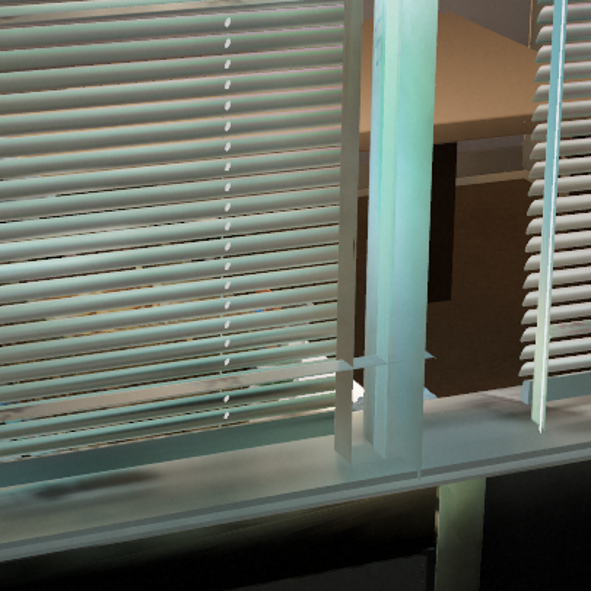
[INFO] range to pixel column 188, row 559 (m): 2.16
[INFO] depth reading for pixel column 82, row 555 (m): 2.11
[INFO] pixel column 584, row 483 camera distance (m): 2.32
